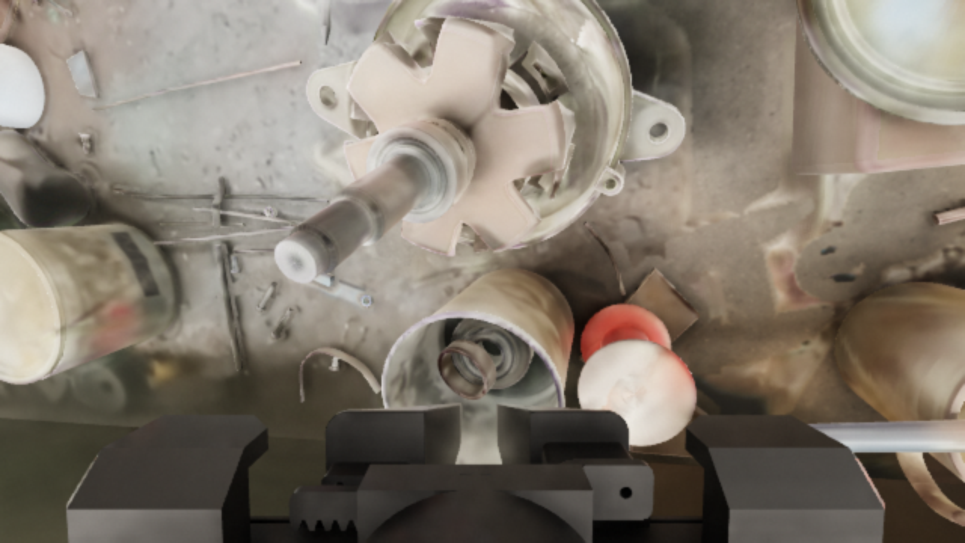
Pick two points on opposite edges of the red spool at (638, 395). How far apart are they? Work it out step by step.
True size ≈ 8.4 cm
Opposite edges: (594, 313), (664, 441)
Size in pixels = √((664 - 594)² + (441 - 313)²) = 146 px
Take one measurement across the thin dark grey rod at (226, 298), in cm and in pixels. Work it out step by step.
True size ≈ 11.0 cm
Opposite edges: (217, 244), (239, 370)
Size in pixels = √((239 - 217)² + (370 - 244)²) = 128 px
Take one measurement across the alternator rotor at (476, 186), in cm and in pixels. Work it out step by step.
True size ≈ 8.4 cm
Opposite edges: (366, 138), (539, 214)
Size in pixels = √((539 - 366)² + (214 - 138)²) = 189 px
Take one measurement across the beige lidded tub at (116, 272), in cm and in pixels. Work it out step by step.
True size ≈ 10.1 cm
Opposite edges: (82, 226), (116, 351)
Size in pixels = √((116 - 82)² + (351 - 226)²) = 130 px
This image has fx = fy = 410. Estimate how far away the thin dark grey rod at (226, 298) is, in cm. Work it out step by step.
Distance = focal length · true size / size in pixels = 410 · 11.0 / 128 = 35.2 cm
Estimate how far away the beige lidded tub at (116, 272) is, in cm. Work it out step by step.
Distance = focal length · true size / size in pixels = 410 · 10.1 / 130 = 31.9 cm
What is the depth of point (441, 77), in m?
0.15
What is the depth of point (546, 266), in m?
0.27
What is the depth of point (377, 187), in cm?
11.5
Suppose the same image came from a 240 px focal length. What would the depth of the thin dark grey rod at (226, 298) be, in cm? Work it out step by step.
Distance = focal length · true size / size in pixels = 240 · 11.0 / 128 = 20.6 cm
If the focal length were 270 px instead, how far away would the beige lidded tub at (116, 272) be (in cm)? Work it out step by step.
Distance = focal length · true size / size in pixels = 270 · 10.1 / 130 = 21.0 cm
